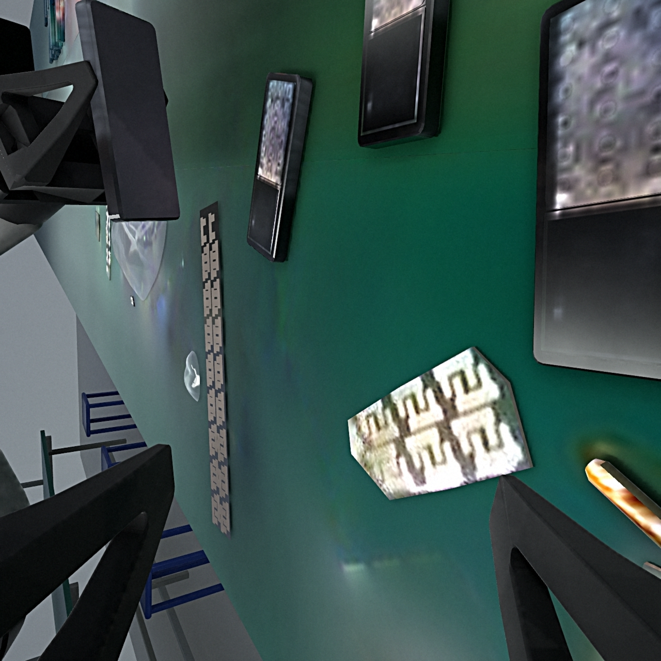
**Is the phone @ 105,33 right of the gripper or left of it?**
left

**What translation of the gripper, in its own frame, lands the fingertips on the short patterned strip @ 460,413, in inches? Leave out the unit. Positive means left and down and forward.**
-2.0, 2.1, 4.3

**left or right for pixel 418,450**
right

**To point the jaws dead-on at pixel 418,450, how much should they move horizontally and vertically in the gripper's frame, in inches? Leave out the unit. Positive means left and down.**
-1.4, 3.4

